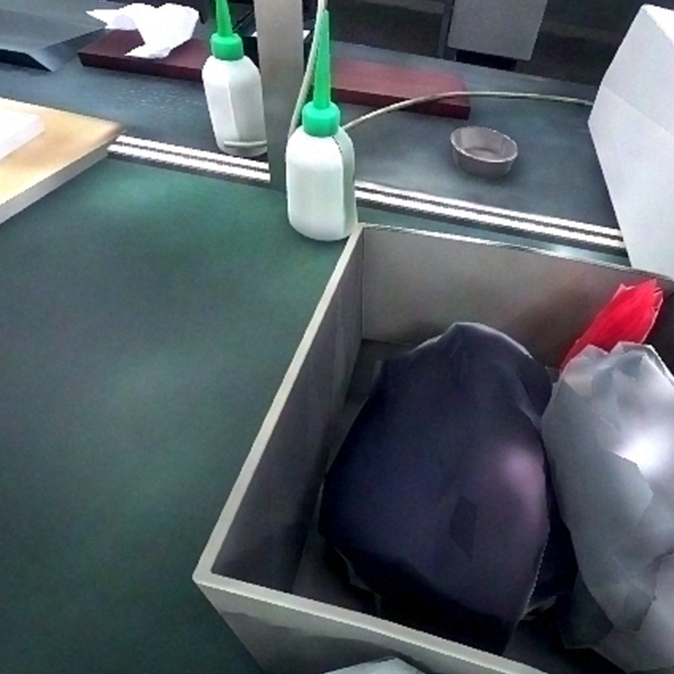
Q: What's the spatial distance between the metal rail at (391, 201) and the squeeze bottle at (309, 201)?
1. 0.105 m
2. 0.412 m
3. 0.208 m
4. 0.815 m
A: 1.
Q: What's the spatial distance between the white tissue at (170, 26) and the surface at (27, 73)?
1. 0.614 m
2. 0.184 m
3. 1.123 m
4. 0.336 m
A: 2.
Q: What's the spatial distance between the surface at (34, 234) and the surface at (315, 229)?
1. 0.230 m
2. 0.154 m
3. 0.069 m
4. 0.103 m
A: 1.
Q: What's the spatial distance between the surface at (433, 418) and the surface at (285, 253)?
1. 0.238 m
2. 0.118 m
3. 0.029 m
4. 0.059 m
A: 1.
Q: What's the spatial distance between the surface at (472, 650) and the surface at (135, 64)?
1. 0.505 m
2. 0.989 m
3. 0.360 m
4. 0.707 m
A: 4.
